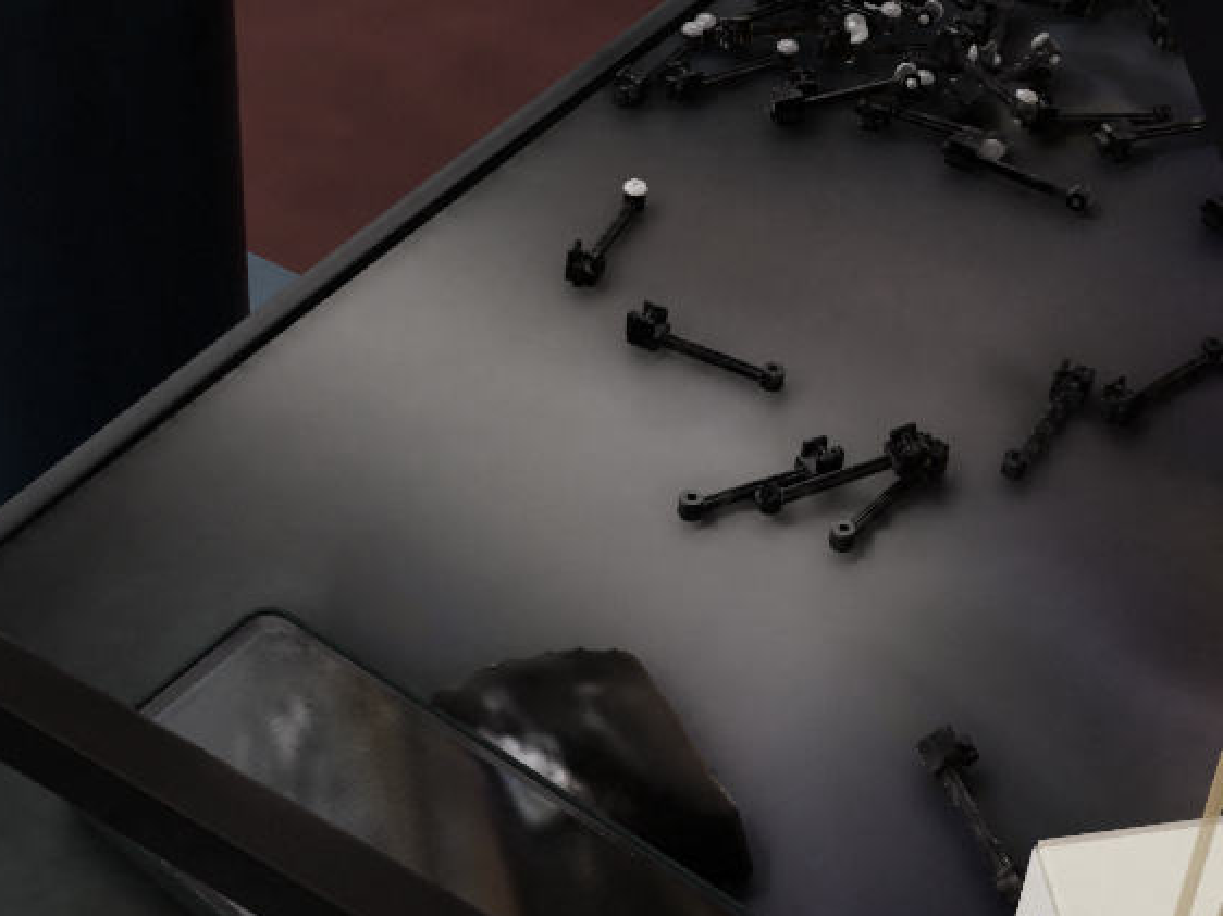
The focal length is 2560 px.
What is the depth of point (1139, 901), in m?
0.452
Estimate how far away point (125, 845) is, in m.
0.588
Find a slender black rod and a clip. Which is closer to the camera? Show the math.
Slender black rod: pixel (593, 270), depth ≈ 76.5 cm
Clip: pixel (908, 449), depth ≈ 68.9 cm
Comparison: 68.9 < 76.5
Closer to the camera: clip
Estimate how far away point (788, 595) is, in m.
0.671
